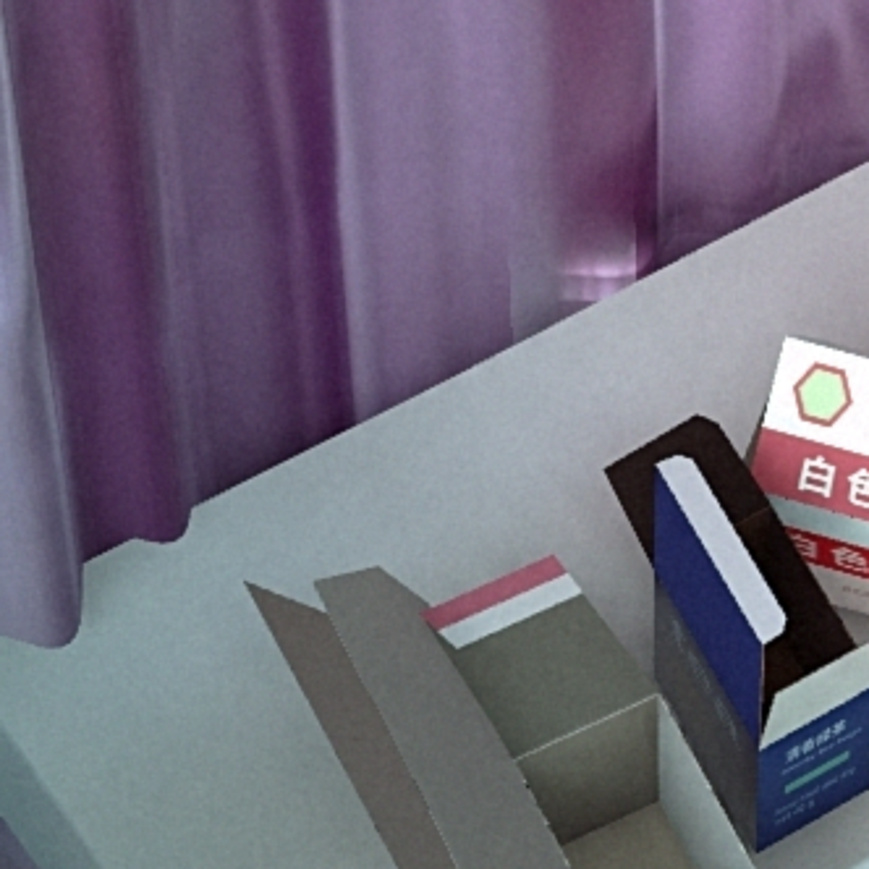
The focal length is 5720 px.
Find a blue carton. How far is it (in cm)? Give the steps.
Location: (697, 532)
Edges: (639, 447), (843, 803)
Span in the image = √((843 - 639)² + (803 - 447)²) = 410 px
True span ≈ 18.8 cm
Depth = focal length × true span / span in the image = 5720 × 18.8 / 410 = 262.3 cm
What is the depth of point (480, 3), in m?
2.690
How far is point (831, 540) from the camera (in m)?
2.675
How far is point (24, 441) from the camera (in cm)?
256.4
